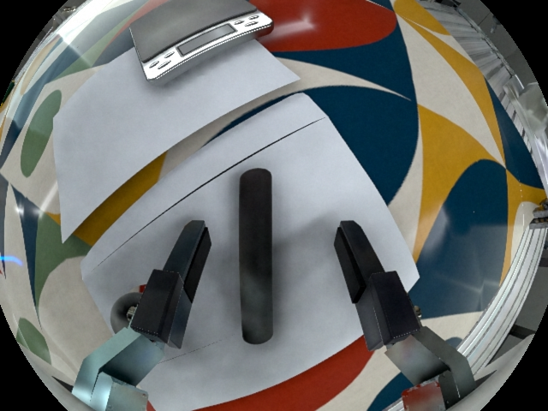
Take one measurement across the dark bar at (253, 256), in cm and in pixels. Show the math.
True size ≈ 1.5 cm
Endpoints: (238, 256), (272, 256)
Apparent size = 272 - 238 = 34 px
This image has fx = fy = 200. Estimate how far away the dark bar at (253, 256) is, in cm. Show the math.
Depth = focal length * true size / apparent size = 200 * 1.5 / 34 = 8.8 cm
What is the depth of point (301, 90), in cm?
11.5
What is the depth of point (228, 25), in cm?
10.5
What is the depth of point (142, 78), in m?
0.115
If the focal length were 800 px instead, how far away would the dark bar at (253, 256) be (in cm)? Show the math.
Depth = focal length * true size / apparent size = 800 * 1.5 / 34 = 35.3 cm
